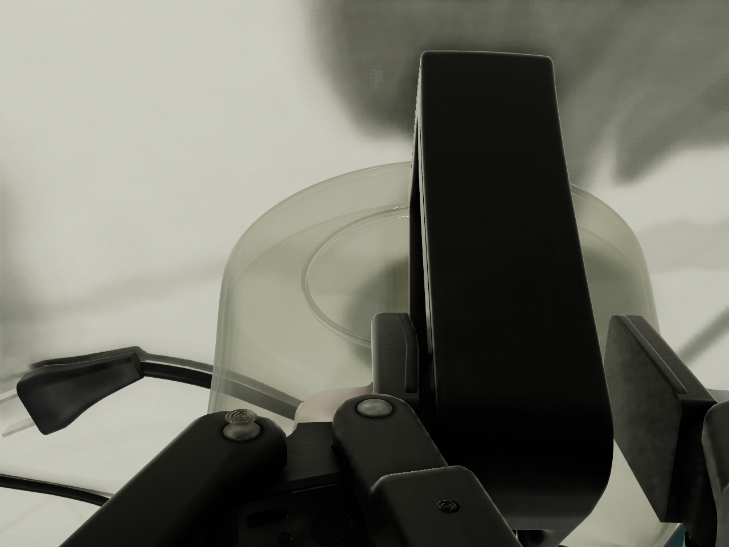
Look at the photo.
- closer: pixel [676, 68] or pixel [106, 350]: pixel [676, 68]
- measured depth of pixel [67, 229]: 0.239 m
- pixel [459, 409] observed depth: 0.122 m
- depth at pixel [450, 294]: 0.133 m
